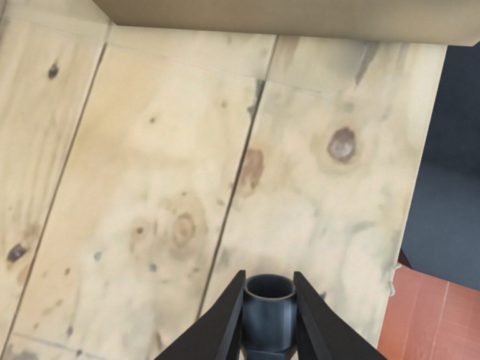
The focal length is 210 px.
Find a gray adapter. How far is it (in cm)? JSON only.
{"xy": [277, 340], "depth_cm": 8.4}
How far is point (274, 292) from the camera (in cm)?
10.6
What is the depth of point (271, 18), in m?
0.114
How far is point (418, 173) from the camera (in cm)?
46.6
